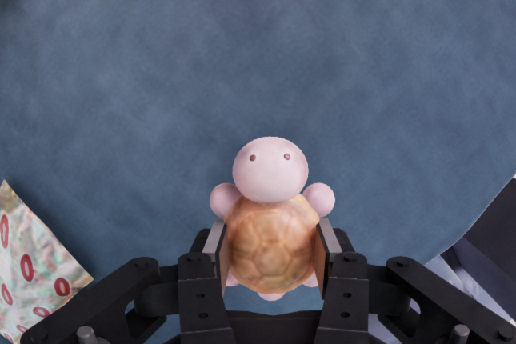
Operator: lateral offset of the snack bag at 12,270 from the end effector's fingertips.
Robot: Left by 184 millimeters.
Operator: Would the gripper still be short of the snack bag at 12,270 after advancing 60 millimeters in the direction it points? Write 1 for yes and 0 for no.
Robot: 0
